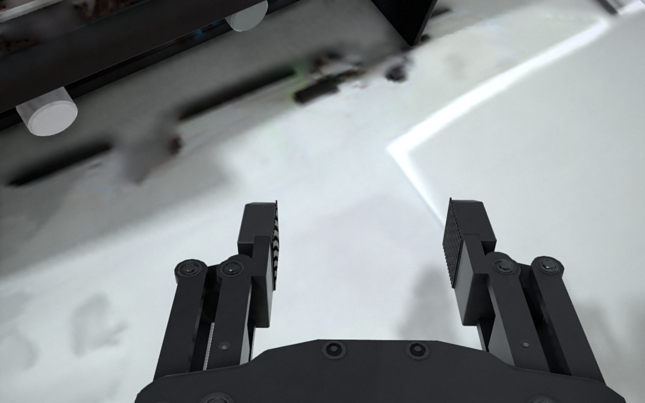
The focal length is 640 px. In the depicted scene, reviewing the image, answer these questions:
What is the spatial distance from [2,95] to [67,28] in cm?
3.5

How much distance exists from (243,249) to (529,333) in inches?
2.76

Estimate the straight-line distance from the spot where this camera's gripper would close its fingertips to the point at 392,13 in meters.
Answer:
0.264

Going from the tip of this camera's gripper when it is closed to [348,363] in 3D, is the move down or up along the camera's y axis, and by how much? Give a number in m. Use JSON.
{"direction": "down", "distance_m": 0.026}

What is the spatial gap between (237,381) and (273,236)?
4.9 cm

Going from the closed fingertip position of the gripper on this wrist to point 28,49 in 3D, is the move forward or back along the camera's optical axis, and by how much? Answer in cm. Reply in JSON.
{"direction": "forward", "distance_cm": 4.8}

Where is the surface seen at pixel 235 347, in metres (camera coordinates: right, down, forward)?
(-0.018, 0.030, 0.132)

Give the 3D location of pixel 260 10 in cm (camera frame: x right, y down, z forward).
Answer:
(-3.4, -10.4, 34.8)

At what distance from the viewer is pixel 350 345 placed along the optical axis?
0.127 meters

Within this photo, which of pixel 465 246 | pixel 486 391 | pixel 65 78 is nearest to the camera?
pixel 486 391

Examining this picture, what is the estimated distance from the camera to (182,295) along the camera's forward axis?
0.144 metres

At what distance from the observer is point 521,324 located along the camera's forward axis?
136 millimetres

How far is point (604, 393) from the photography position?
0.389ft

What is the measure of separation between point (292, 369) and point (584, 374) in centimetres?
5.7

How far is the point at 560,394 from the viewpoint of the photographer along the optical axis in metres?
0.118

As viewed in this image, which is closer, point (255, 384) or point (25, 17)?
point (255, 384)

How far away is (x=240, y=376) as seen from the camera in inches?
4.77

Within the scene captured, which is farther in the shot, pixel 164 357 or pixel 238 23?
pixel 238 23

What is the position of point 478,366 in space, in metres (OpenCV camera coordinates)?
(0.030, 0.032, 0.123)

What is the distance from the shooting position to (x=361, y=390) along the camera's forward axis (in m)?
0.119

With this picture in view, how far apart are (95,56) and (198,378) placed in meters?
0.170

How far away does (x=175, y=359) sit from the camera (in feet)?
0.425

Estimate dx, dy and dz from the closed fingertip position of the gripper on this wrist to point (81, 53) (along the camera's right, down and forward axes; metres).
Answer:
(-0.103, -0.062, 0.066)

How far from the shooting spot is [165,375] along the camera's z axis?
126mm

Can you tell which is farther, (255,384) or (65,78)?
(65,78)

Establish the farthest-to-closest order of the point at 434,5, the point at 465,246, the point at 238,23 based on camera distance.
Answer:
the point at 434,5, the point at 238,23, the point at 465,246

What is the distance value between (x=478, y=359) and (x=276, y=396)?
0.040m
